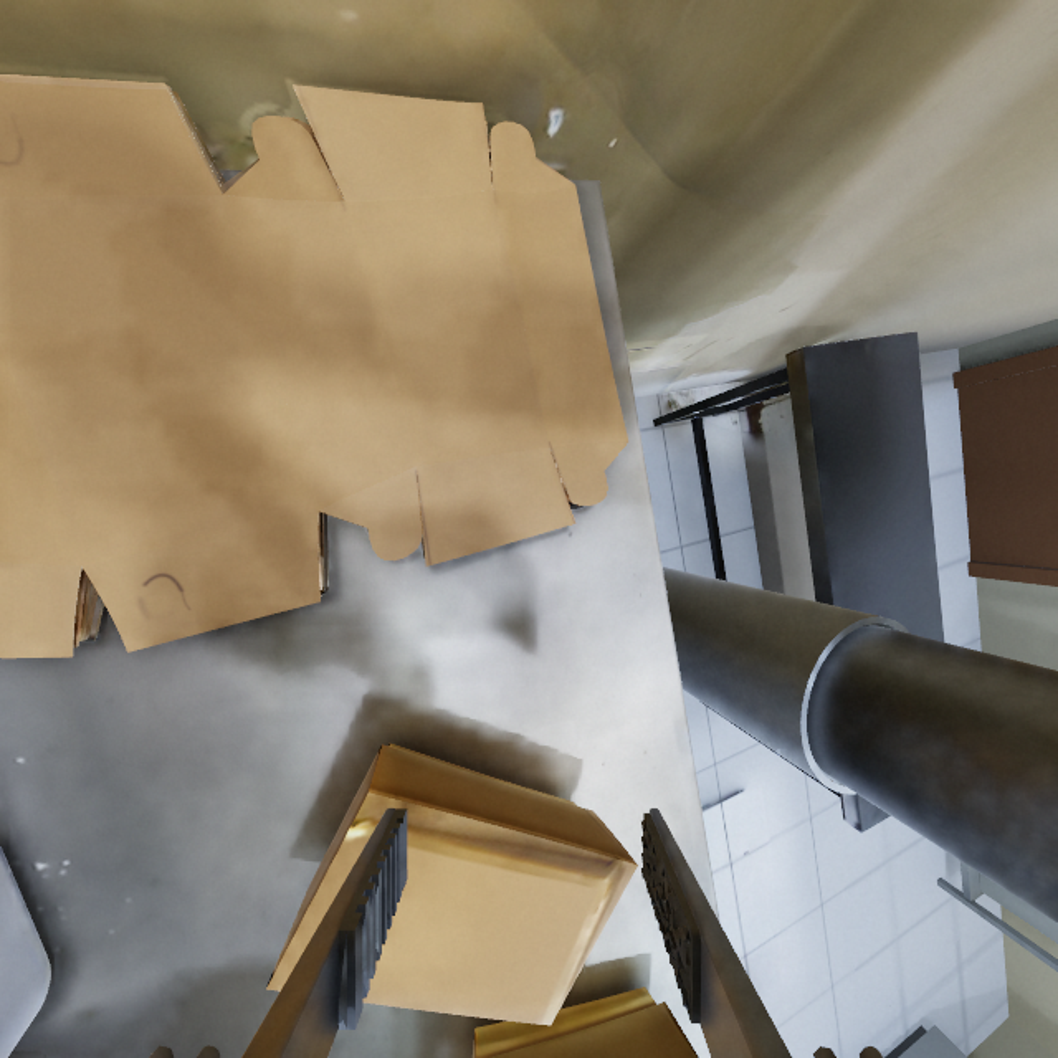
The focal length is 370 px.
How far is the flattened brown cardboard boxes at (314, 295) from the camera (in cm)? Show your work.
Actual span ≈ 23.5 cm
Endpoints: (314, 88), (314, 603)
Apparent span = 603 − 88 = 515 px
Distance from the camera = focal length × actual span / apparent span = 370 × 23.5 / 515 = 16.9 cm
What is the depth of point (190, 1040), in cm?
19.3
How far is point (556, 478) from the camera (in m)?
0.215
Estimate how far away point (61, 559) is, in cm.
15.4
